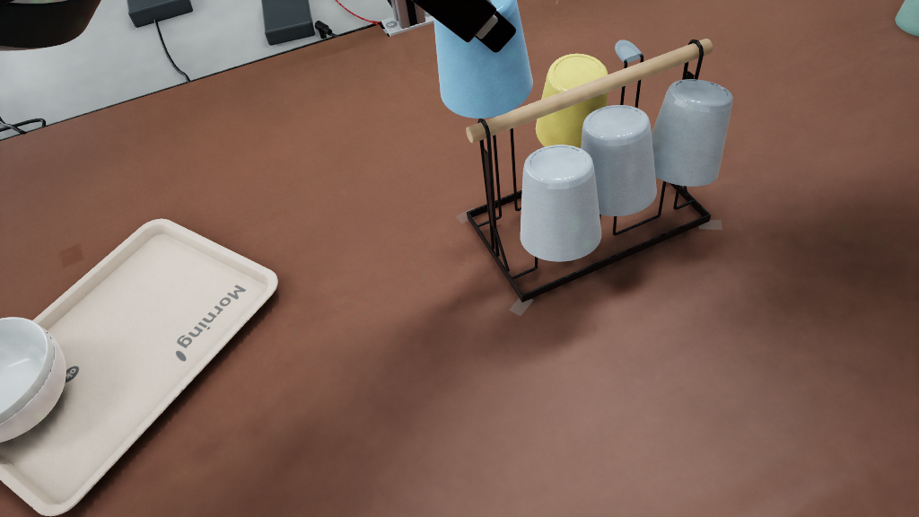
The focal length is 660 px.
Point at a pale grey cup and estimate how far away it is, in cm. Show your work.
Pixel: (572, 232)
Opposite edges: (560, 144), (560, 261)
Size in the image = 261 - 144 = 117 px
Physical size ≈ 10.2 cm
Depth = focal length · physical size / size in the image = 660 · 10.2 / 117 = 57.5 cm
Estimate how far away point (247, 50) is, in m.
1.045
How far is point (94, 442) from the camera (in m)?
0.616
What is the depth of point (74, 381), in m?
0.663
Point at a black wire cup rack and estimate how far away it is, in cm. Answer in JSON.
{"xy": [629, 77], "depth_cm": 60.1}
